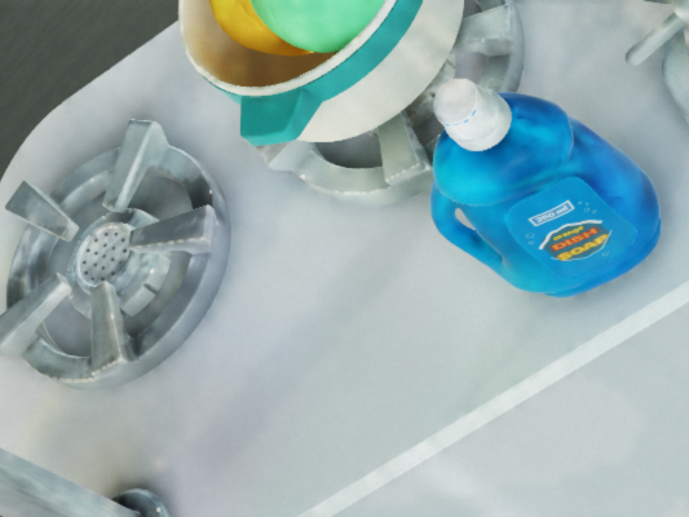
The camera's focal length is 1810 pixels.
Out of the surface at (215, 356) and the surface at (561, 253), which one is the farther away? Answer in a sentence.
The surface at (215, 356) sits farther back.

What distance is the blue bottle @ (595, 226) from the camera at? Tell me briefly.
Roughly 0.705m.

So how far is the surface at (215, 356) from the surface at (522, 164)? Answer in a sentence.
They're about 0.227m apart.

From the camera, how far is the surface at (398, 392)? Tell me briefly.
Approximately 0.779m.

Find the depth of the surface at (95, 113). Tell me briefly.
0.959m from the camera.

